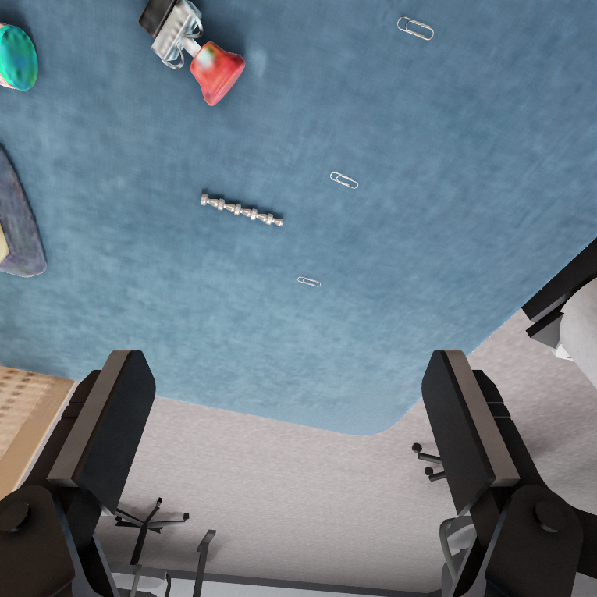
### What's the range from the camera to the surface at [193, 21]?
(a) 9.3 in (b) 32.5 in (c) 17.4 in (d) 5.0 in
a

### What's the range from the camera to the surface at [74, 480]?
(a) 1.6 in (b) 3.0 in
b

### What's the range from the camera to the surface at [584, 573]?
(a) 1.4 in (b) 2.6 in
b

